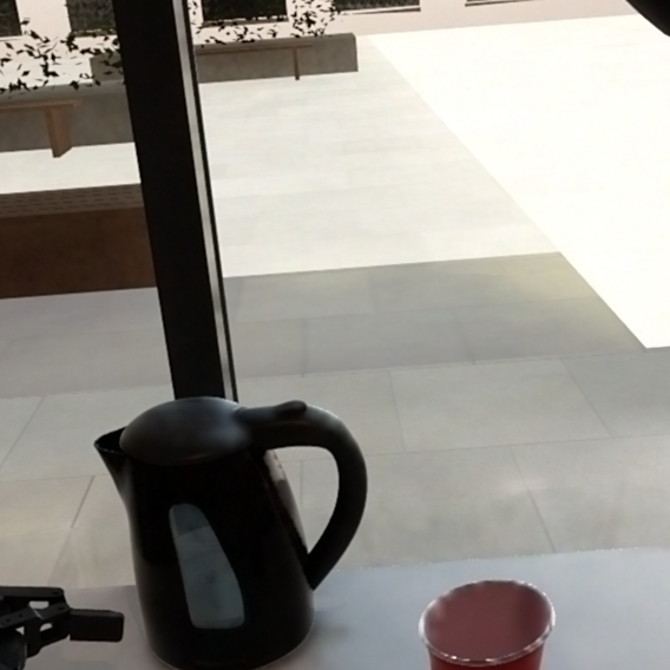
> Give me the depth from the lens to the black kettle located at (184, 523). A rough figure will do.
0.72m
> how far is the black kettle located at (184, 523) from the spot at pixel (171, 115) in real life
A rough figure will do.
0.35m
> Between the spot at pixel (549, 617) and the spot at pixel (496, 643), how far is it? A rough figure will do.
0.08m
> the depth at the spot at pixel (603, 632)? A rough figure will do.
0.79m
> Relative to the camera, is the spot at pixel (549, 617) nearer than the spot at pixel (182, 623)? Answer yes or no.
yes
